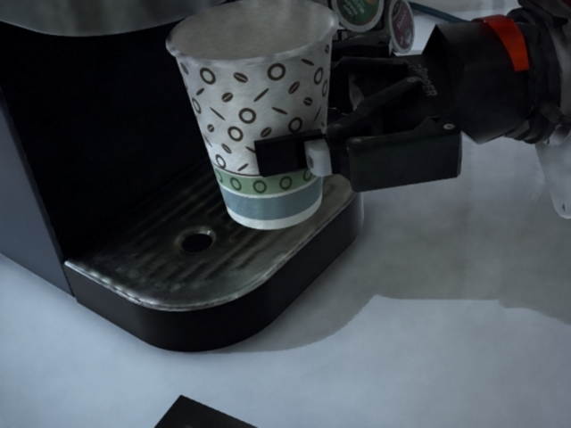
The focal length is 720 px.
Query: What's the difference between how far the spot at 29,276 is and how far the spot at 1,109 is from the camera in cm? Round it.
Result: 11
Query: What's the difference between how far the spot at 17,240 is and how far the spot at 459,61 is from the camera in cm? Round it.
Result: 8
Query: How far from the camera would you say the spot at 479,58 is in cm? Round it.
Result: 39
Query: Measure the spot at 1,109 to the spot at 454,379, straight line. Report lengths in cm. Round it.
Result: 29
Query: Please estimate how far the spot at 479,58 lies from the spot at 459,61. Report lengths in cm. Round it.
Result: 2
